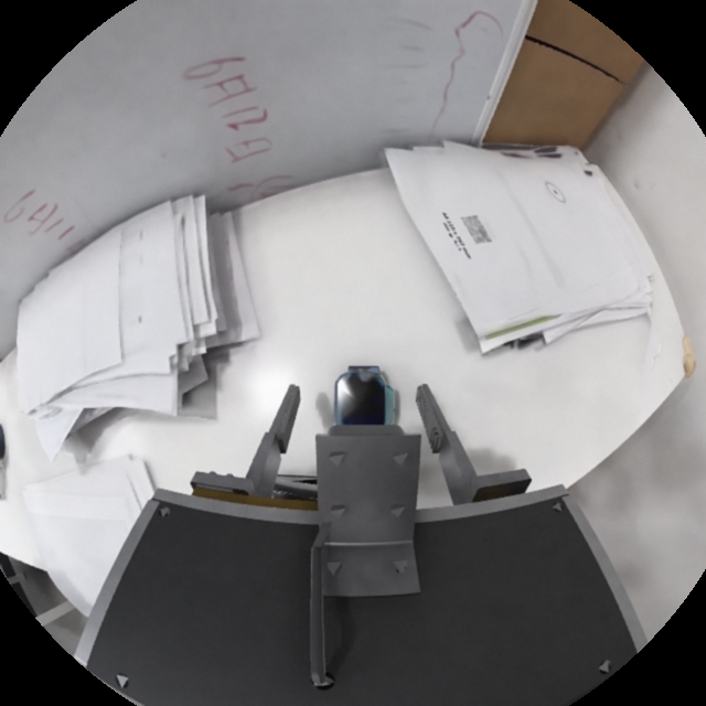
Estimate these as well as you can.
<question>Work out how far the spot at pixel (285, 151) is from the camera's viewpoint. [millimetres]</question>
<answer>223 millimetres</answer>
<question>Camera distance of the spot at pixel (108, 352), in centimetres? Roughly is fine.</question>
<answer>18 centimetres</answer>
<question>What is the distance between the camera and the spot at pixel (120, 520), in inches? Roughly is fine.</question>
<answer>8 inches</answer>
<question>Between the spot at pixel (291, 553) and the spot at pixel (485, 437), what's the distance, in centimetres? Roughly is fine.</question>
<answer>20 centimetres</answer>
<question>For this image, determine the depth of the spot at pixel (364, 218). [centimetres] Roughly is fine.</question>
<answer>26 centimetres</answer>
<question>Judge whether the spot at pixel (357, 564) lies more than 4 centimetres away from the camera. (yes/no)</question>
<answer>Yes</answer>
